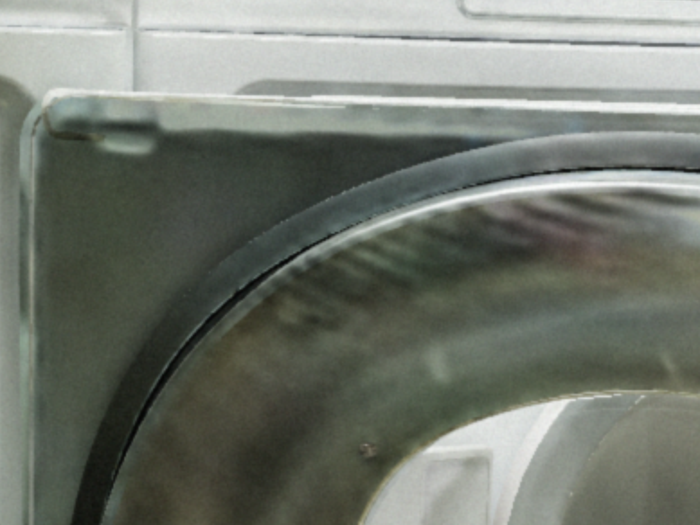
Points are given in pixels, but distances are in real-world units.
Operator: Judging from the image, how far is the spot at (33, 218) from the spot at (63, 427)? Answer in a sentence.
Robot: The distance is about 0.10 meters.
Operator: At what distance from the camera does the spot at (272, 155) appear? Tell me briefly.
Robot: Around 1.22 meters.
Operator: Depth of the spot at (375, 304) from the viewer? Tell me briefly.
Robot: 1.21 meters or so.
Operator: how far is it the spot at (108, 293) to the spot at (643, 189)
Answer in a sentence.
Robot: That's roughly 0.25 meters.
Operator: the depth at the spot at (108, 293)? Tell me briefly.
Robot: Looks like 1.24 meters.
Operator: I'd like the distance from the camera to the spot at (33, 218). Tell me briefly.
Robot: About 1.25 meters from the camera.
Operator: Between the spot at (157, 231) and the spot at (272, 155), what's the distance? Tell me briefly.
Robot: Approximately 0.06 meters.
